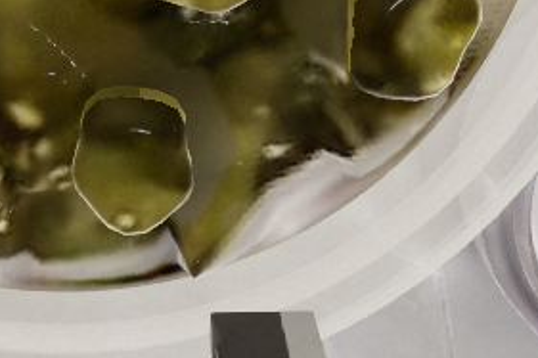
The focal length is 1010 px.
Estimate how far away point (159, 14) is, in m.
0.190
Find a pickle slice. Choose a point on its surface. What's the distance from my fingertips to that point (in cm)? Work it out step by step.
Where the fingertips would meet: at (86, 344), depth ≈ 15.0 cm
Pickle slice: at (142, 190), depth ≈ 19.2 cm
Forward = object depth - fingertip depth = 19.2 - 15.0 = 4.2 cm
Right of the fingertips ≈ 0.9 cm
Down from the fingertips ≈ -1.7 cm
Total distance = √(forward² + right² + down²) = √(4.2² + 0.9² + (-1.7)²) = 4.6 cm
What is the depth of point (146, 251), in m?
0.205
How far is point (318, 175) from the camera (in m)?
0.202
